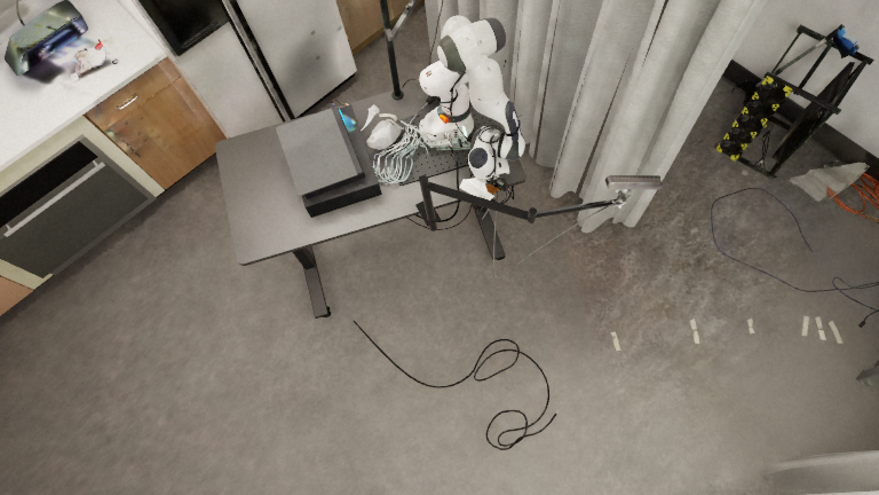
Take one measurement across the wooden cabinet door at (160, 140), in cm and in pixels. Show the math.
Physical size ≈ 44.3 cm
Edge pixels: (134, 160), (204, 108)
Size in pixels = √((204 − 134)² + (160 − 108)²) = 87 px
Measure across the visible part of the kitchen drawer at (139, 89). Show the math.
Physical size ≈ 44.8 cm
Edge pixels: (94, 122), (173, 65)
Size in pixels = √((173 − 94)² + (122 − 65)²) = 97 px
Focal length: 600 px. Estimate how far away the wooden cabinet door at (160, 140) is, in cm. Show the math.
Distance from the camera = focal length × physical size ÷ size in pixels = 600 × 44.3 ÷ 87 = 305.5 cm
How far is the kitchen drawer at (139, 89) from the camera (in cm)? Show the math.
Distance from the camera = focal length × physical size ÷ size in pixels = 600 × 44.8 ÷ 97 = 277.1 cm
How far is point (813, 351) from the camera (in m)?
2.882
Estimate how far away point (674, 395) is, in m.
2.856
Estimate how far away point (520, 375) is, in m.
2.949
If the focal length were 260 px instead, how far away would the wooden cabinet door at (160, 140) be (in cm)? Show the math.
Distance from the camera = focal length × physical size ÷ size in pixels = 260 × 44.3 ÷ 87 = 132.4 cm
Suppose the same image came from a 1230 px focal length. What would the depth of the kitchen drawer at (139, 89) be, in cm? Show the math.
Distance from the camera = focal length × physical size ÷ size in pixels = 1230 × 44.8 ÷ 97 = 568.1 cm
